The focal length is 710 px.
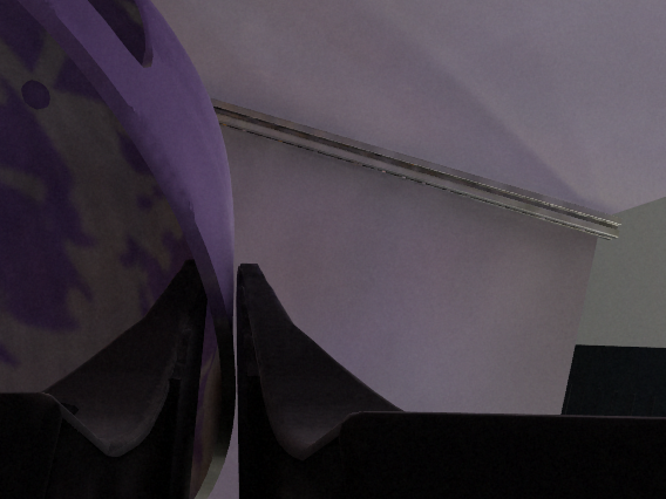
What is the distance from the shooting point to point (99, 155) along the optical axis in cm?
21.2

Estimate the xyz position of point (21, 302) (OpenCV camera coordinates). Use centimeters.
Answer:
(-10.1, 1.7, 22.5)

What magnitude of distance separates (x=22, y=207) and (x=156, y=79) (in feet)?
0.438

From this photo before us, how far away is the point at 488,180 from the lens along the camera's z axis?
104.2 centimetres

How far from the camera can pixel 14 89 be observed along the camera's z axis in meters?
0.208

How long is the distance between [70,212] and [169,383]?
0.152 metres

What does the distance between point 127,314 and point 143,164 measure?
46 mm

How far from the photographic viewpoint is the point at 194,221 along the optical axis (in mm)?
103

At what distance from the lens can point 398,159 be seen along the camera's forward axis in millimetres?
1032

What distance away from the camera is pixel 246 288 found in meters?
0.127

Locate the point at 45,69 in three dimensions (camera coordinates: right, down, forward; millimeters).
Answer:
(-86, -54, 202)

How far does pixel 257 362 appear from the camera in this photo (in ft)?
0.309

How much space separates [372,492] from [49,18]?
0.078 metres

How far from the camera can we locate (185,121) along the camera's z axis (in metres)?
0.119

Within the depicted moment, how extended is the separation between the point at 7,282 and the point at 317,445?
0.211 metres

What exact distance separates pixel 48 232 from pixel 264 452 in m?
0.167

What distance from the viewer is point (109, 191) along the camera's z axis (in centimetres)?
21.5

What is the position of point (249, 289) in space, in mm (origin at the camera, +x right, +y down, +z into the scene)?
(-15, 7, 126)
